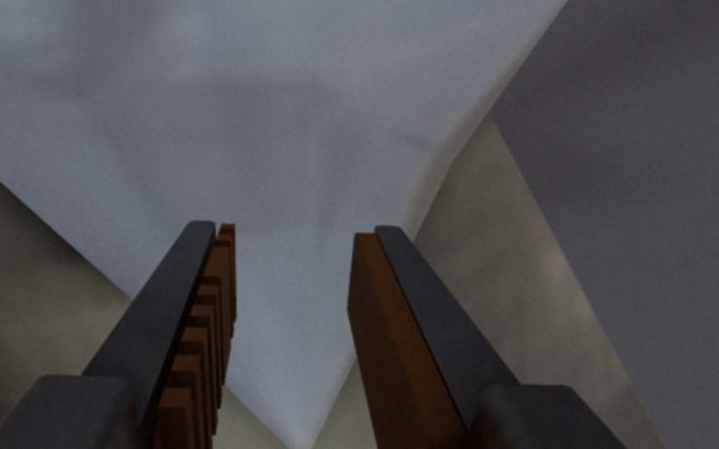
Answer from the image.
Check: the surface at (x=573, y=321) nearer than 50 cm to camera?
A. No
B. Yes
B
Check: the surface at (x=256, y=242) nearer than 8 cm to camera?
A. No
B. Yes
A
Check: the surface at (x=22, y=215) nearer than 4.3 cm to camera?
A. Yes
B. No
B
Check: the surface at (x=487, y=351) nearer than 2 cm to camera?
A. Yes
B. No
B
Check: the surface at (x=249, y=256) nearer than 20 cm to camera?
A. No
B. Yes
B
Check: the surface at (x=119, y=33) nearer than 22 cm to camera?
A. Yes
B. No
A
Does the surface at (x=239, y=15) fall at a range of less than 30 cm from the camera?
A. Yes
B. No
A
